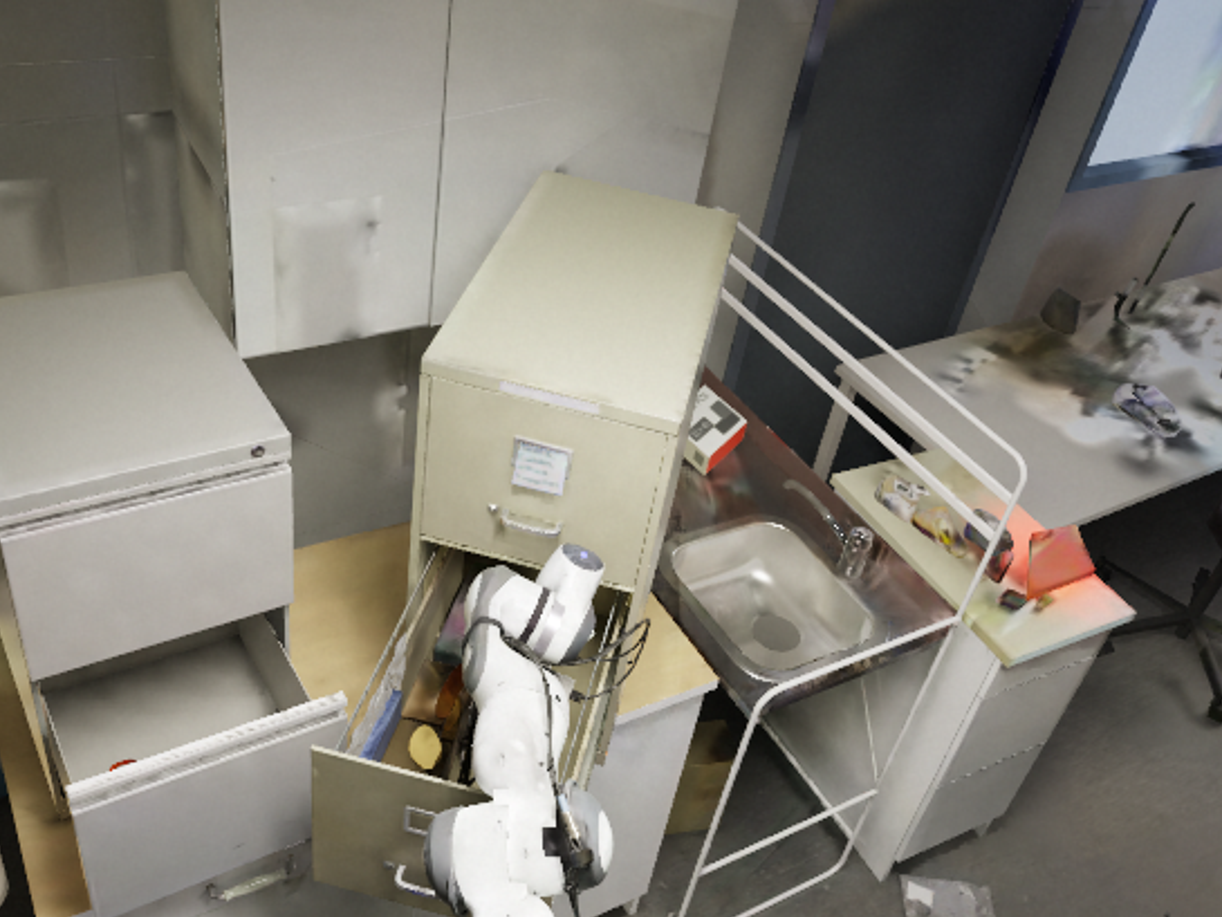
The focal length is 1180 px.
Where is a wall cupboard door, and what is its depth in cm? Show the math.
Pixel: (366, 48)
Opposite edges: (222, 140), (441, 140)
Size in the image = 441 − 222 = 219 px
Actual size ≈ 38.0 cm
Distance from the camera = focal length × actual size ÷ size in the image = 1180 × 38.0 ÷ 219 = 204.7 cm
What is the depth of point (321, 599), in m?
2.328
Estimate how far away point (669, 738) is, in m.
2.414
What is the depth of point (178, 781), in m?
1.612
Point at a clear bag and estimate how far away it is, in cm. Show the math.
Pixel: (958, 900)
Opposite edges: (901, 896), (992, 907)
Size in the image = √((992 − 901)² + (907 − 896)²) = 92 px
Actual size ≈ 24.4 cm
Distance from the camera = focal length × actual size ÷ size in the image = 1180 × 24.4 ÷ 92 = 313.0 cm
